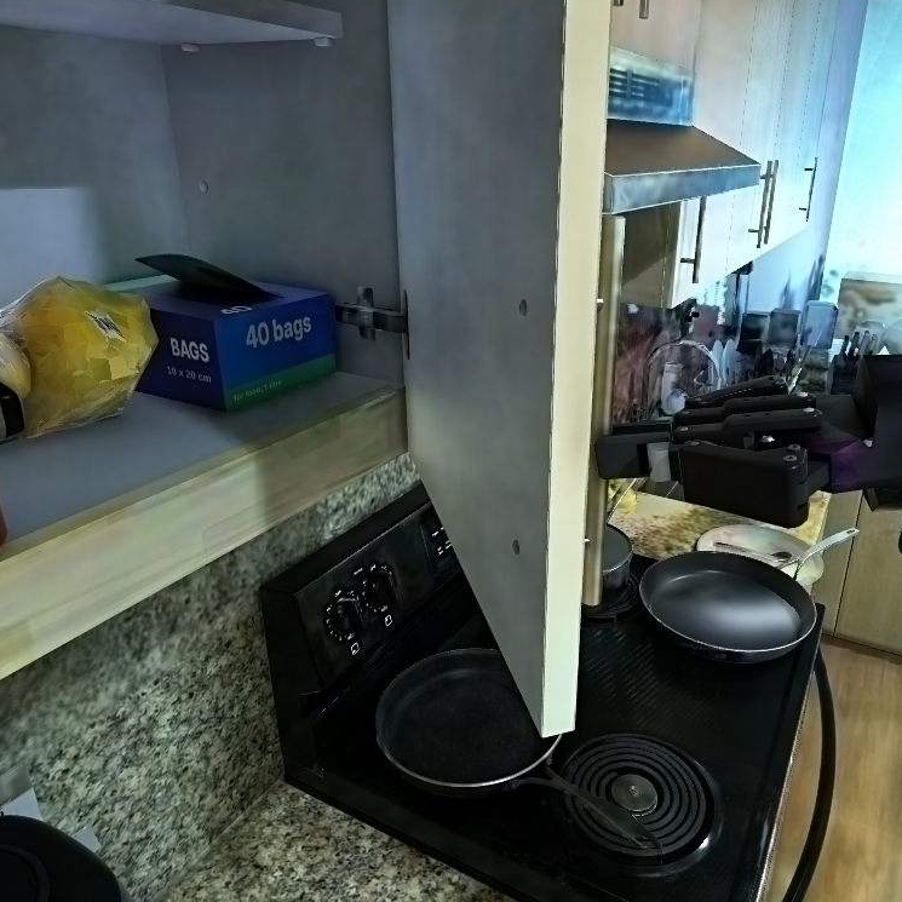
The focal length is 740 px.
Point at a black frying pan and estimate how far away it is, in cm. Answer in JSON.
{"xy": [765, 601], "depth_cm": 141.7}
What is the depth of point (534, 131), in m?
0.30
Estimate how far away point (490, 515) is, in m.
0.43
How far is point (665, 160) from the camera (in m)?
0.84
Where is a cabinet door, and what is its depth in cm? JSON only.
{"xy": [538, 500], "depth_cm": 34.6}
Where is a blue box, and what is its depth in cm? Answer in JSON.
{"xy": [195, 321], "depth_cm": 60.1}
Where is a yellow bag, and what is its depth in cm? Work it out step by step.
Location: (63, 369)
Edge pixels: (30, 290), (86, 424)
Apparent size = √((86 - 30)² + (424 - 290)²) = 145 px
True size ≈ 10.7 cm
Depth = focal length · true size / apparent size = 740 · 10.7 / 145 = 54.6 cm
